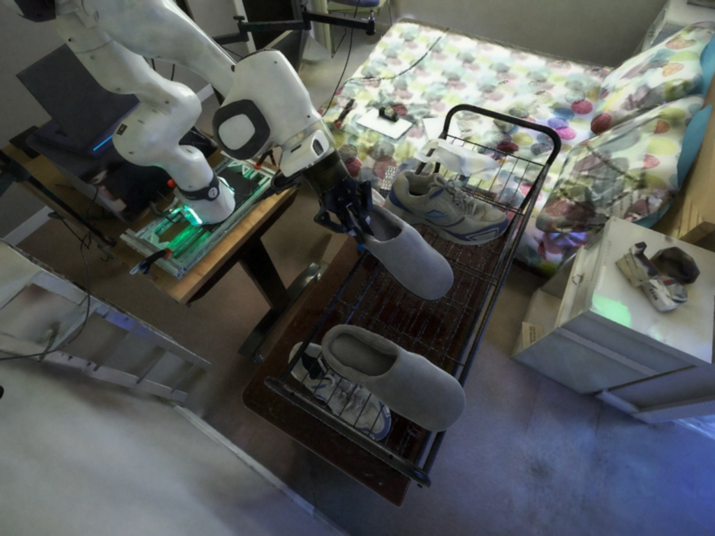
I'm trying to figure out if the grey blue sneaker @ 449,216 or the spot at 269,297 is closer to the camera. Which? grey blue sneaker @ 449,216
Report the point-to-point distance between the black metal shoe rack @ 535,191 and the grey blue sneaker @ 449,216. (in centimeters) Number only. 27.4
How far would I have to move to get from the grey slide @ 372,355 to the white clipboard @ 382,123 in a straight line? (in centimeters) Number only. 176.4
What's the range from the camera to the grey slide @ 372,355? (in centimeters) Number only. 58.5
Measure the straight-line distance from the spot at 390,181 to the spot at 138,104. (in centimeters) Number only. 90.2
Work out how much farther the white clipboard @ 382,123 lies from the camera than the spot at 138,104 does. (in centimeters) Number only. 88.7
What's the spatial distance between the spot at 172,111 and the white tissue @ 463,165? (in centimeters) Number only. 74.1
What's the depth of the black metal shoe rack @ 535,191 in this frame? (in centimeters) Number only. 79.7
